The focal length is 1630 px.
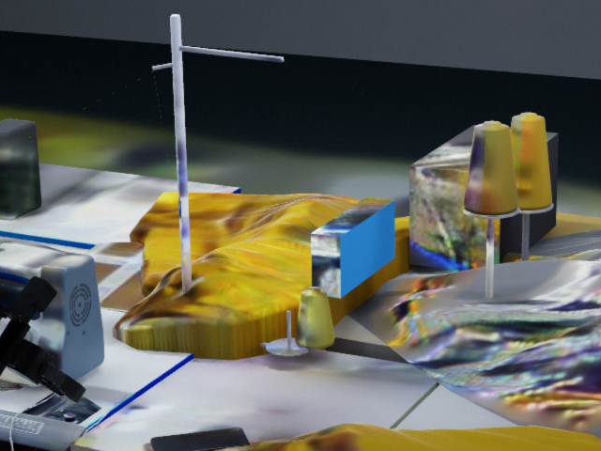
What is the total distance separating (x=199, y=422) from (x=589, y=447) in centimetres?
65.6

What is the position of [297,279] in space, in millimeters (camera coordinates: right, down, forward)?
(-6, 105, 3161)

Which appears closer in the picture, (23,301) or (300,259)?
(23,301)

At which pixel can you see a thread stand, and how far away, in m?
(183, 175), 3.035 m

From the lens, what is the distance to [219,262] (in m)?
3.15

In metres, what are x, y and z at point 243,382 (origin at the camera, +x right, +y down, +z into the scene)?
(-0.102, 0.283, 2.930)

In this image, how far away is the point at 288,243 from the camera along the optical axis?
3329 millimetres

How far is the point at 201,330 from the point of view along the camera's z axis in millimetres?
3027

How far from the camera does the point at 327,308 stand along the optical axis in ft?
9.82

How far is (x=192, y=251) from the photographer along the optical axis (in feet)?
11.71

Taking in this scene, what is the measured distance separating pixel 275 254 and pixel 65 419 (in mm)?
652

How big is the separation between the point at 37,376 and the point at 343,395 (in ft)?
1.79

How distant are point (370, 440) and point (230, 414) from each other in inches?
12.96

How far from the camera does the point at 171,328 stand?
3038 mm

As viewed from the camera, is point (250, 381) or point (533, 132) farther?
point (533, 132)

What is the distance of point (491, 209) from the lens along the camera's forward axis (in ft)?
9.96

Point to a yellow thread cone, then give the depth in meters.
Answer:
[511,181], 3.043 meters

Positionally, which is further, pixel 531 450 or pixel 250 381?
pixel 250 381

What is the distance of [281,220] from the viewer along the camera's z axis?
135.83 inches
